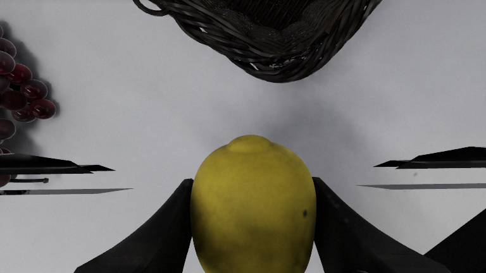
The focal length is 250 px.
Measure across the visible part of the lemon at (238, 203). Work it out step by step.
True size ≈ 5.5 cm
Endpoints: (190, 203), (316, 203)
Size in the image = 316 − 190 = 126 px
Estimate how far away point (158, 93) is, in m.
0.234
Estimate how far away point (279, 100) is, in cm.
22.8
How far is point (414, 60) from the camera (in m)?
0.213
